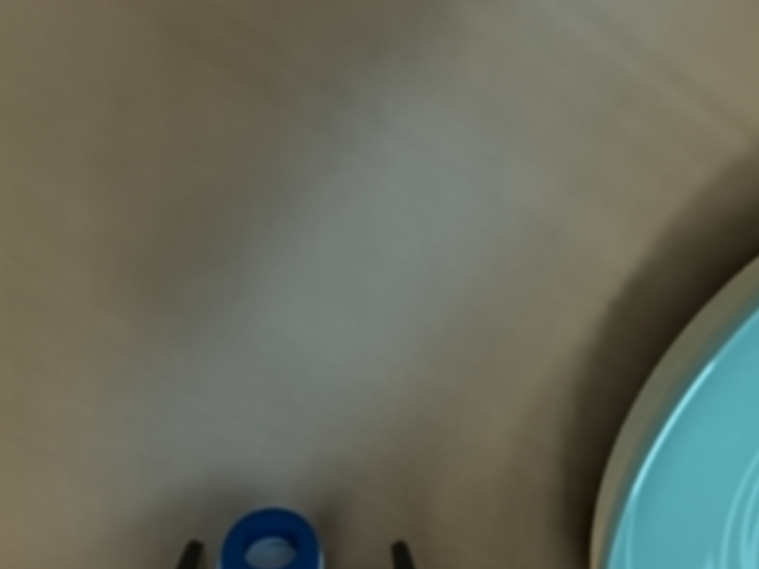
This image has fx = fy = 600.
| the point at column 464, row 290 offset from the fingertips along pointing direction (m) | 0.026 |
| the point at column 464, row 290 alignment move from the gripper axis (m; use signs: + is right and down) | [+0.034, -0.044] |
| end effector tip to the point at column 124, row 499 distance (m) | 0.045 |
